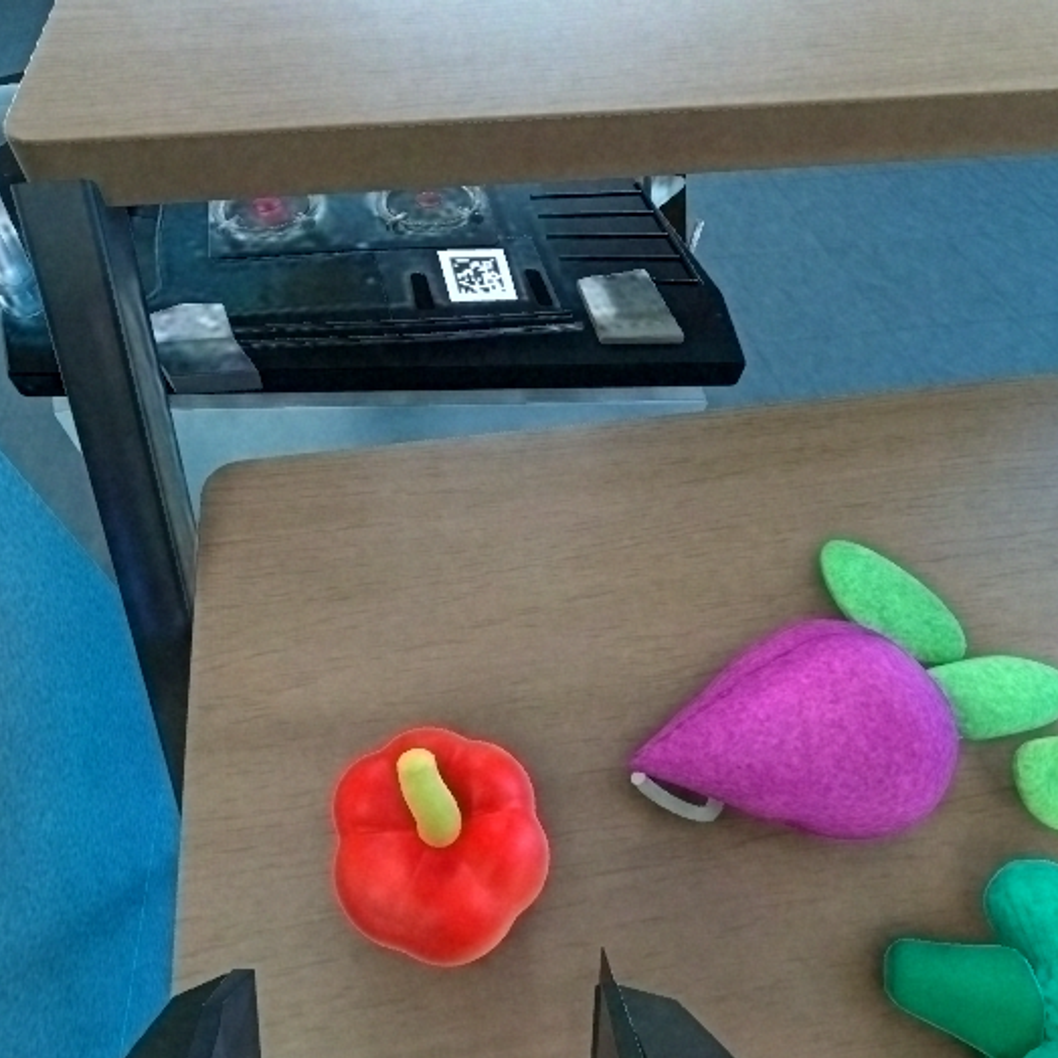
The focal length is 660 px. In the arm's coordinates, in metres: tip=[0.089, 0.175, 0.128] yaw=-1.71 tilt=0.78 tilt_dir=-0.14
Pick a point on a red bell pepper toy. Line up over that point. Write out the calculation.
Red bell pepper toy: at (439, 791)
Going straight down, the gripper lands at: (429, 1020)
Offset right in the image: about 0.003 m
Offset up in the image: about 0.036 m
Image right, in the arm's axes = (cos(yaw), sin(yaw)) = (cos(-1.71), sin(-1.71)) = (-0.139, -0.990)
Image up, in the arm's axes = (-sin(yaw), cos(yaw)) = (0.990, -0.139)
Move = offset right * image right + offset up * image up = 0.003 * (-0.139, -0.990) + 0.036 * (0.990, -0.139) = (0.035, -0.008) m
Target = tip + move = (0.089, 0.175) + (0.035, -0.008) = (0.124, 0.167) m
Length of the move = sqrt(0.035^2 + (-0.008)^2) = 0.036 m
Lined up before moving (within 0.02 m)? 0.036 >= 0.02, so no
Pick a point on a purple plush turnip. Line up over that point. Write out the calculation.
Purple plush turnip: at (794, 731)
Going straight down, the gripper lands at: (429, 1020)
Offset right in the image: about 0.086 m
Offset up in the image: about 0.057 m
Image right, in the arm's axes = (cos(yaw), sin(yaw)) = (cos(-1.71), sin(-1.71)) = (-0.139, -0.990)
Image up, in the arm's axes = (-sin(yaw), cos(yaw)) = (0.990, -0.139)
Move = offset right * image right + offset up * image up = 0.086 * (-0.139, -0.990) + 0.057 * (0.990, -0.139) = (0.044, -0.093) m
Target = tip + move = (0.089, 0.175) + (0.044, -0.093) = (0.133, 0.082) m
Length of the move = sqrt(0.044^2 + (-0.093)^2) = 0.103 m
Lined up before moving (within 0.02 m)? 0.103 >= 0.02, so no
